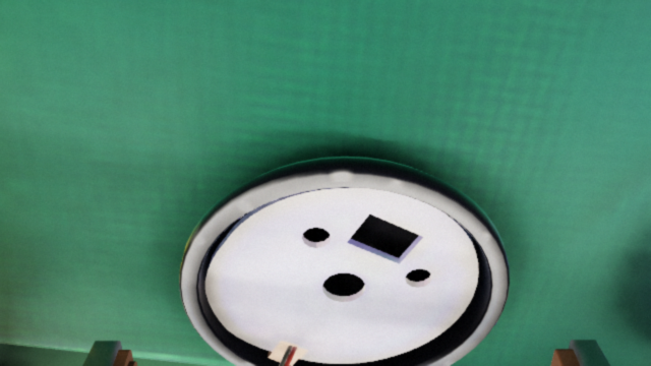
Query: Can you tell how far the spot at pixel (451, 288) is from the camera?
Result: 0.141 meters.
Query: Can you tell how far the spot at pixel (297, 166) is from the camera?
Result: 0.120 meters.
Query: Can you tell how far the spot at pixel (430, 331) is from the camera?
Result: 0.150 meters.
Query: Can you tell how far the spot at pixel (259, 337) is from the camera?
Result: 0.151 meters.
Query: Can you tell how far the spot at pixel (590, 350) is from the camera?
Result: 0.117 meters.
